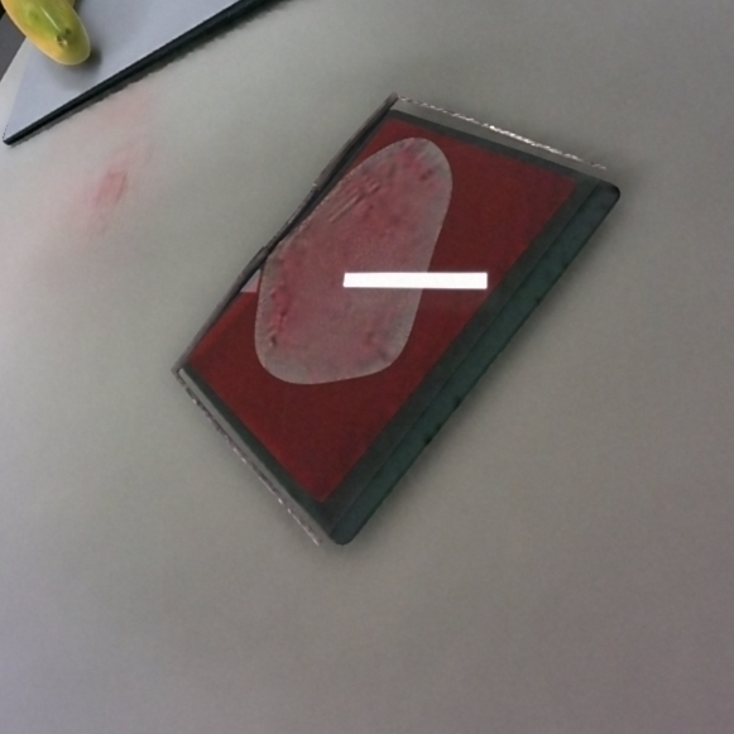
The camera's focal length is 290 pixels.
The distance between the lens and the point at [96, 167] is 0.162 m.
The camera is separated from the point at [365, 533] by 0.082 m.
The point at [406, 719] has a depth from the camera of 0.071 m.
